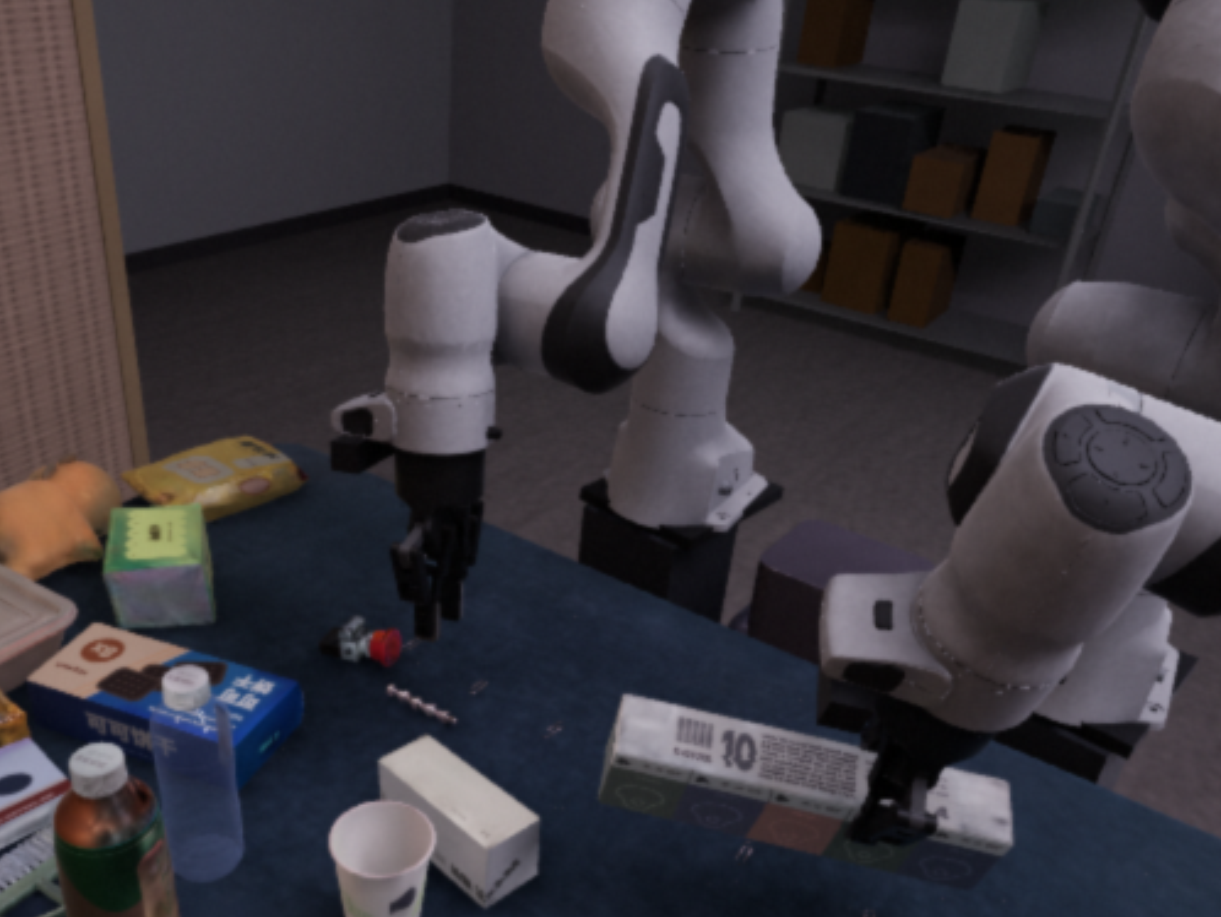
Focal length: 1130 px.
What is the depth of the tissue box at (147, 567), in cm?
107.7
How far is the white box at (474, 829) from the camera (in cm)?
87.8
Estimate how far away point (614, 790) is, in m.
0.80
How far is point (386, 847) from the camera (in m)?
0.83
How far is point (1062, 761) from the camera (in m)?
1.08
